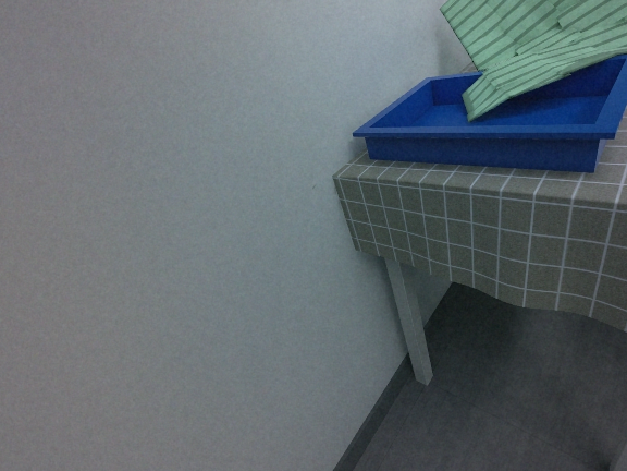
Report the depth difference of the spot at x=492, y=415 with respect to the tub near x=586, y=112.
[A] 54.5 cm [B] 37.6 cm
-> [B] 37.6 cm
Determine whether the spot at x=170, y=107 is positioned at a distance of less than 32 cm from the camera.
[A] Yes [B] No
-> [B] No
Of the spot at x=339, y=341 and the spot at x=229, y=172, which one is farther from the camera?
[A] the spot at x=229, y=172 [B] the spot at x=339, y=341
-> [B] the spot at x=339, y=341
